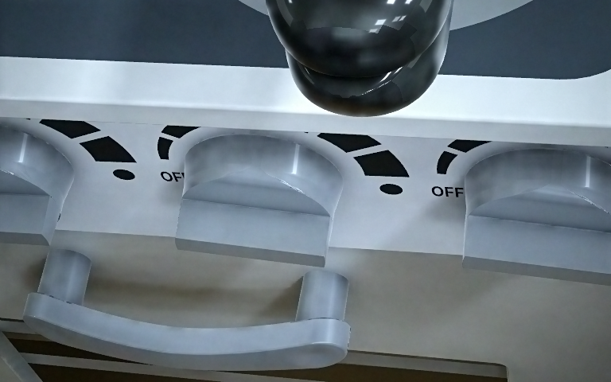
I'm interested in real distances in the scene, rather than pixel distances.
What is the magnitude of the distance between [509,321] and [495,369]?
6.2 centimetres

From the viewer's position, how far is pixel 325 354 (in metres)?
0.445

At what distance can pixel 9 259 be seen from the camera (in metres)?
0.480

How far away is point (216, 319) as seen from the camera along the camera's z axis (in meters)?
0.497

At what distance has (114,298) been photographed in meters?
0.494

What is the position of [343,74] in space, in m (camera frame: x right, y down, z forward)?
(0.006, -0.018, 0.238)

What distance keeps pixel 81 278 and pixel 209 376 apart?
4.61 inches

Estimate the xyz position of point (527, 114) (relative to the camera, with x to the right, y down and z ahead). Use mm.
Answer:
(47, -16, 326)

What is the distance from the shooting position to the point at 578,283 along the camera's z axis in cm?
43.0

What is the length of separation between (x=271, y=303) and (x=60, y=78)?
15.0 centimetres

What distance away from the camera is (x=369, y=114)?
24.6 cm

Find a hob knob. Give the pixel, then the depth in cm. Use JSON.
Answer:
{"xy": [227, 187], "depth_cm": 37.7}

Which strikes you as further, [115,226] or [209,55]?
[115,226]

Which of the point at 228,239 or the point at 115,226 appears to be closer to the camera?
the point at 228,239

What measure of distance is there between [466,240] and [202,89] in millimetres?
76

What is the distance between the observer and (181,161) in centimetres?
39.6

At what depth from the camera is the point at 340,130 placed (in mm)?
339
